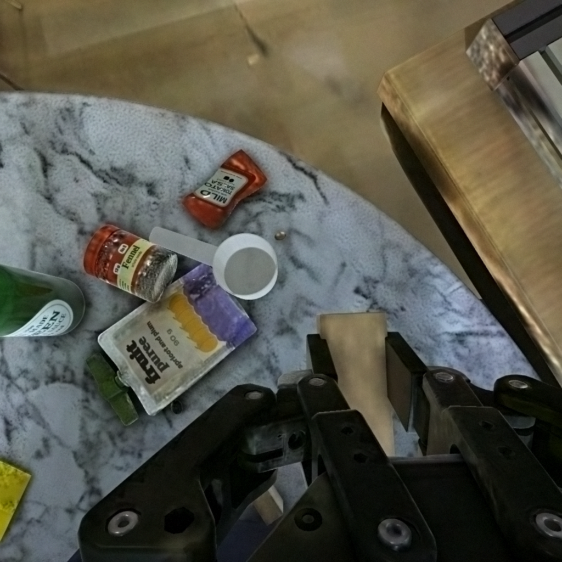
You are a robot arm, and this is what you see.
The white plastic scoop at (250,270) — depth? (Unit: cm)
35.6 cm
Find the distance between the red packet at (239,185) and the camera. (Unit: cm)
35.6 cm
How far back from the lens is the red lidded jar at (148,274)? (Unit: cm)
31.3 cm
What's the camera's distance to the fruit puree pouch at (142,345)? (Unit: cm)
33.3 cm
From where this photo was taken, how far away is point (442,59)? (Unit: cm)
32.0 cm
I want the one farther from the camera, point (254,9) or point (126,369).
point (254,9)
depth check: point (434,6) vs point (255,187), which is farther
point (434,6)
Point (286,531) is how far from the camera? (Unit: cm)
7.4 cm
